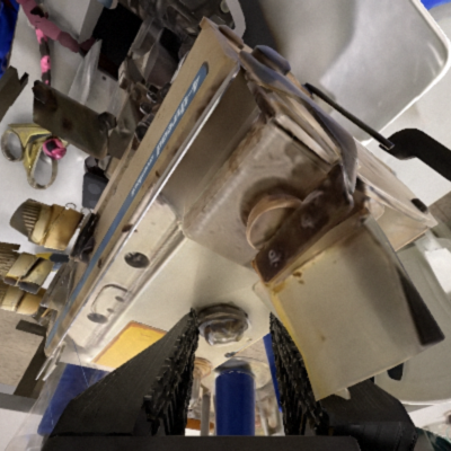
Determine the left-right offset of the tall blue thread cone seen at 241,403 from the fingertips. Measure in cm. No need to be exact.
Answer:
1 centimetre right.
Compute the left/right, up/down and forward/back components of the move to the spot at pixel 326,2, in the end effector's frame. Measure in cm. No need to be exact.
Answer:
Go 6 centimetres right, 16 centimetres up and 9 centimetres forward.
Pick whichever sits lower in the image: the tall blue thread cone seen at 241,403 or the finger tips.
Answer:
In the image, the tall blue thread cone seen at 241,403 appears lower than the finger tips.
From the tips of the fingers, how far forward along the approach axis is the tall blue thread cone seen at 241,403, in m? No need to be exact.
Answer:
0.19 metres.
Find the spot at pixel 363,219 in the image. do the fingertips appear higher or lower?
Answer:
The fingertips are lower in the image.
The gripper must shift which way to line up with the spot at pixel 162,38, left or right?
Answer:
Left.
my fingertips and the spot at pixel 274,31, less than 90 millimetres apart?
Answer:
No.
